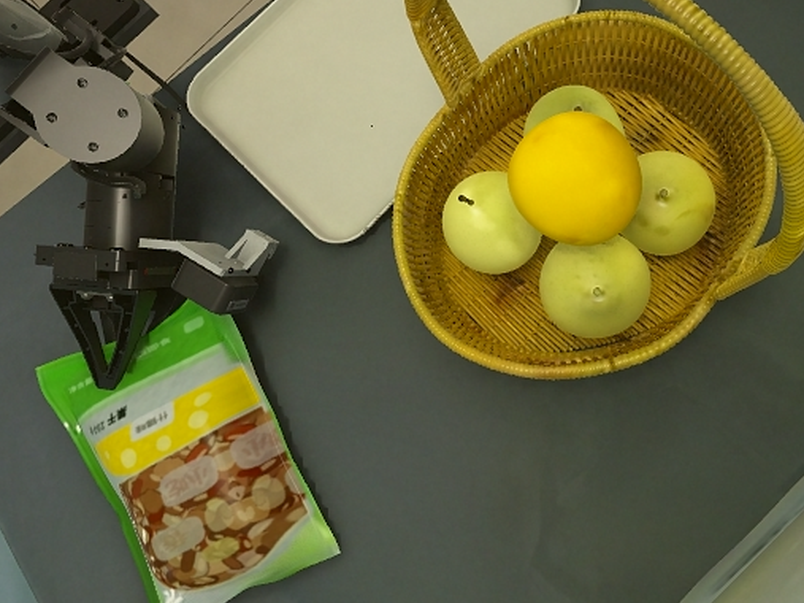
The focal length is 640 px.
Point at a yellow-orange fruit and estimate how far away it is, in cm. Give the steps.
Location: (568, 175)
Endpoints: (528, 131), (624, 227)
Span in the image = √((624 - 528)² + (227 - 131)²) = 136 px
Real span ≈ 8.3 cm
Distance from the camera = focal length · real span / span in the image = 640 · 8.3 / 136 = 39.1 cm
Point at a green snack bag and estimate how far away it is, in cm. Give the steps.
Location: (181, 418)
Endpoints: (112, 504), (278, 425)
Span in the image = √((278 - 112)² + (504 - 425)²) = 184 px
Real span ≈ 13.1 cm
Distance from the camera = focal length · real span / span in the image = 640 · 13.1 / 184 = 45.6 cm
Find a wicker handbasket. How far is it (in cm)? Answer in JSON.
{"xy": [731, 256], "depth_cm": 41.3}
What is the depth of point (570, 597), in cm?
43.3
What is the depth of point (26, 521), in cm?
49.4
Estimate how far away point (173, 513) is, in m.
0.433
